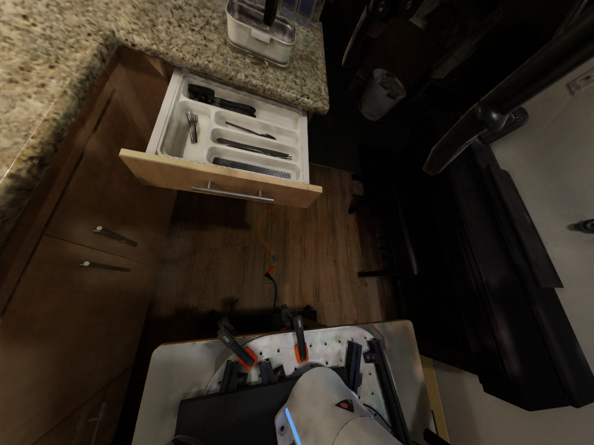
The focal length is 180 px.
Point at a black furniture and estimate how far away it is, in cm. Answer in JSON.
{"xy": [412, 228], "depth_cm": 106.2}
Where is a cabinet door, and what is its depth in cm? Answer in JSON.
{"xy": [92, 340], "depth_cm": 50.9}
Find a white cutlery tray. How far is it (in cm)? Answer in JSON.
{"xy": [207, 145], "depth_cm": 47.8}
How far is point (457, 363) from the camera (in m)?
0.892
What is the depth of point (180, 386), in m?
0.348
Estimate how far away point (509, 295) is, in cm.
73.4
